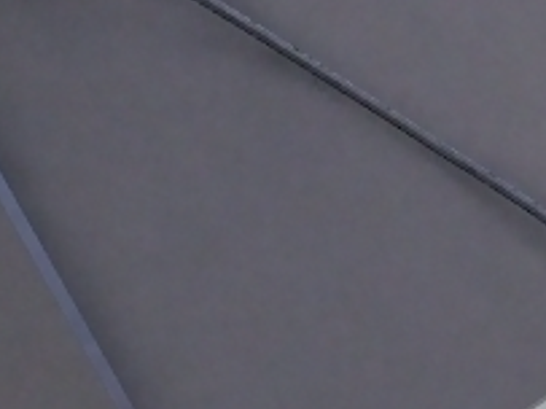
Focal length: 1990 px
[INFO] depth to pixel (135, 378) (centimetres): 59.5
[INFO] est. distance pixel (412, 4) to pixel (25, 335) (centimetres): 17.5
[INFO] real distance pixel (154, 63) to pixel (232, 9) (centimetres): 2.9
